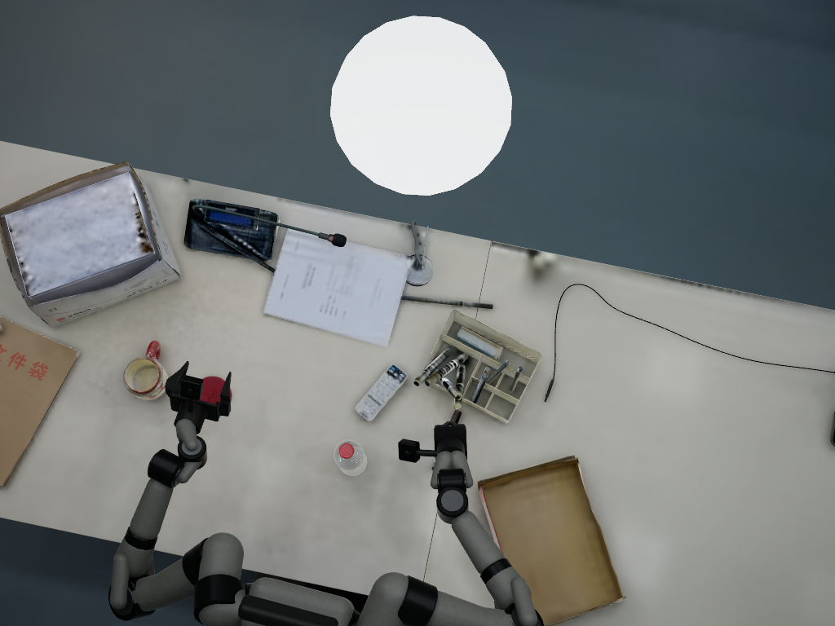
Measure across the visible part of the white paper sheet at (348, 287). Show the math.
Physical span ≈ 29.4 cm
Edge pixels: (275, 267), (399, 302)
Span in the image = √((399 - 275)² + (302 - 267)²) = 129 px
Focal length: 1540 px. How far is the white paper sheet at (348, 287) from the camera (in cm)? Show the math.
Depth = focal length × physical span / span in the image = 1540 × 29.4 / 129 = 351.0 cm
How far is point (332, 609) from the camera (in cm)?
288.0
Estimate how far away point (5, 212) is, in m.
3.39
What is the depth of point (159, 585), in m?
3.06
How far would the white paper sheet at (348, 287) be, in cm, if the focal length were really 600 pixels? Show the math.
Depth = focal length × physical span / span in the image = 600 × 29.4 / 129 = 136.7 cm
